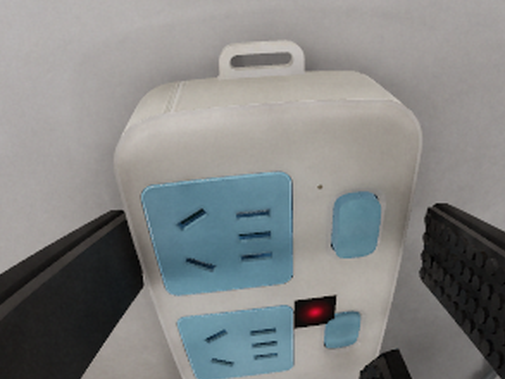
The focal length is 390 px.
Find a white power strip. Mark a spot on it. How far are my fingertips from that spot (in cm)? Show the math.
Where the fingertips would meet: pixel (279, 233), depth ≈ 11.0 cm
White power strip: pixel (255, 326), depth ≈ 11.3 cm
Ahead = object depth - fingertip depth = 11.3 - 11.0 = 0.3 cm
Right of the fingertips ≈ -0.7 cm
Down from the fingertips ≈ 2.7 cm
Total distance = √(ahead² + right² + down²) = √(0.3² + (-0.7)² + 2.7²) = 2.8 cm
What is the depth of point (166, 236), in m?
0.089
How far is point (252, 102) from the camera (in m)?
0.076
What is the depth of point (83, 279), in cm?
6.5
